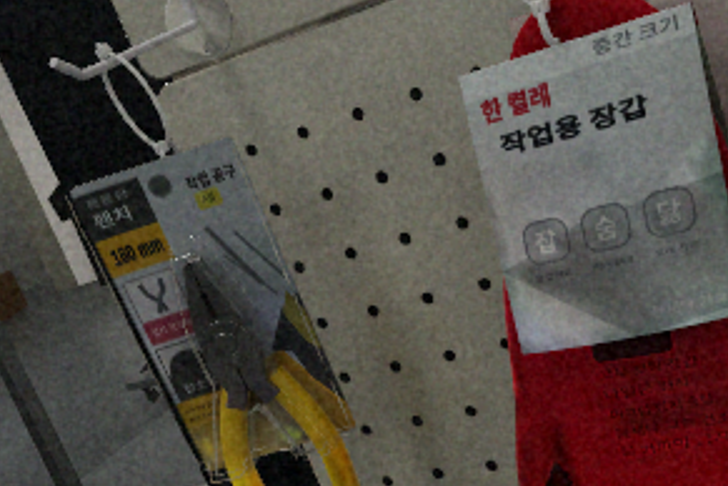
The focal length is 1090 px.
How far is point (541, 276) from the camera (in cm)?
35.3
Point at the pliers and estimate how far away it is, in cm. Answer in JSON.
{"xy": [246, 351], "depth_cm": 43.3}
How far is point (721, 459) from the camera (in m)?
0.354
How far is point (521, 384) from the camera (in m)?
0.381
